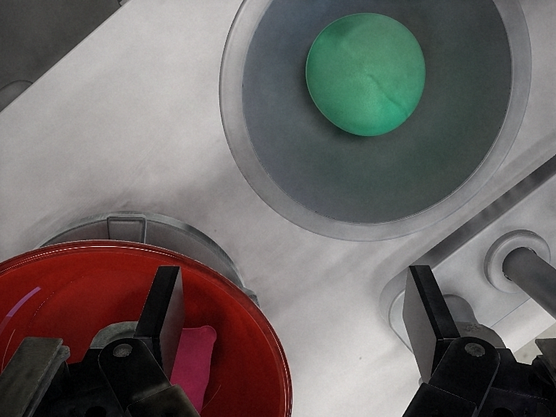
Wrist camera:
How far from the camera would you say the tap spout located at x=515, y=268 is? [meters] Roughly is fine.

0.30

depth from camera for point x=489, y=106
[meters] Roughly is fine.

0.31

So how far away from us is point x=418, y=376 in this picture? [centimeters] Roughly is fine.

35

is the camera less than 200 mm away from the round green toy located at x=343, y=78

no

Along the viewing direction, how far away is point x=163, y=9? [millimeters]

260

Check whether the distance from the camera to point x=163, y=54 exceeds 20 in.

no

